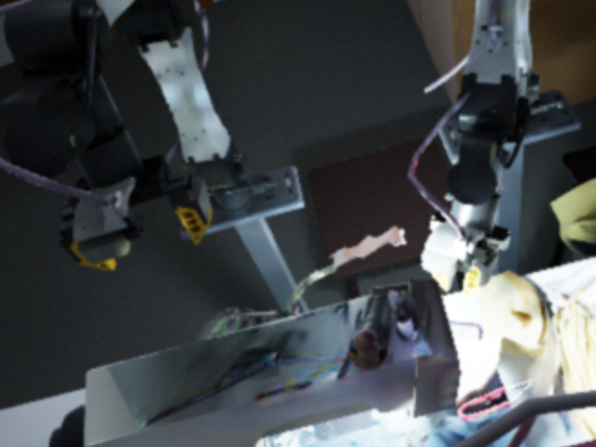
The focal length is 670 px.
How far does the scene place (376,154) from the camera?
1.62 m

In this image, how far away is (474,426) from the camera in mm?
822

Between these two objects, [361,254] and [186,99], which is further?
[186,99]

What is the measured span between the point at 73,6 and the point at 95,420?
408 mm

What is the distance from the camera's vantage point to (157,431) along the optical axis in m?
0.69

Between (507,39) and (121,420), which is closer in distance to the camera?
(121,420)

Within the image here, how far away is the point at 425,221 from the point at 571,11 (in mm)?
799

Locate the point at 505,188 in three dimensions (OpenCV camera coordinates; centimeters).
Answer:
(37.1, -6.2, 119.4)

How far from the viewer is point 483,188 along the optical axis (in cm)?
76.4

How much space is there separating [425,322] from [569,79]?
5.221 ft

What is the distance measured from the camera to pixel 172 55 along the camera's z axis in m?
0.87

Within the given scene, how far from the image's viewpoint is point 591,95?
2.08 metres

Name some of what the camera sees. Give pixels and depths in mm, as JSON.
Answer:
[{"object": "red snips", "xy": [491, 396], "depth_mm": 826}, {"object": "long rectangular box", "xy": [256, 373], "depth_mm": 688}]

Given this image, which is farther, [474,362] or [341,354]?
[474,362]

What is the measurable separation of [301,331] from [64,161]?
28.7 cm

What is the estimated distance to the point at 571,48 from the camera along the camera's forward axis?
1905 mm

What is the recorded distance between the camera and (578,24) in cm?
183.7

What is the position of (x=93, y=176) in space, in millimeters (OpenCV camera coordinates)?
(-201, -47, 670)
